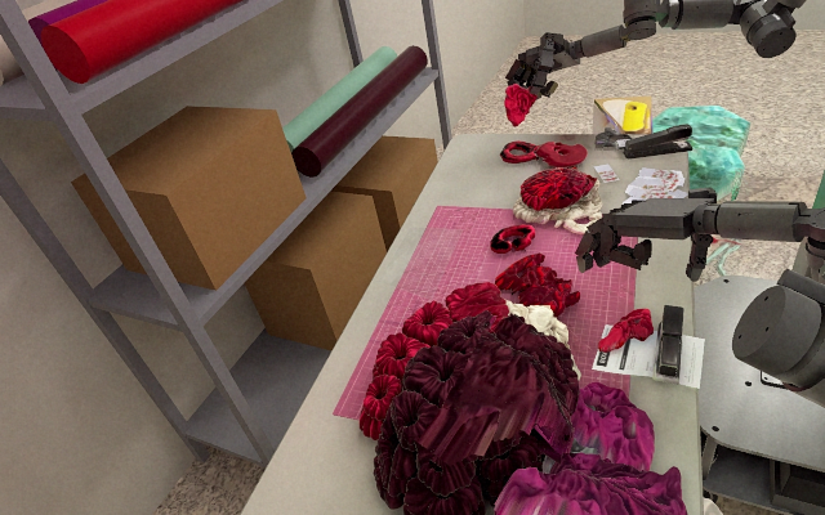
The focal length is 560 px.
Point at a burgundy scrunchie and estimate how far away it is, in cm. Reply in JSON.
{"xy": [462, 332], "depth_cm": 83.1}
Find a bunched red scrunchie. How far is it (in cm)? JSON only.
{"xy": [520, 107], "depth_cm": 136.6}
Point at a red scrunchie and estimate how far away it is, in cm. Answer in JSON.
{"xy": [630, 323], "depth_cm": 94.6}
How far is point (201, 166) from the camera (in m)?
1.20
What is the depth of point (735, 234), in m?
0.73
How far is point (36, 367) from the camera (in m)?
1.29
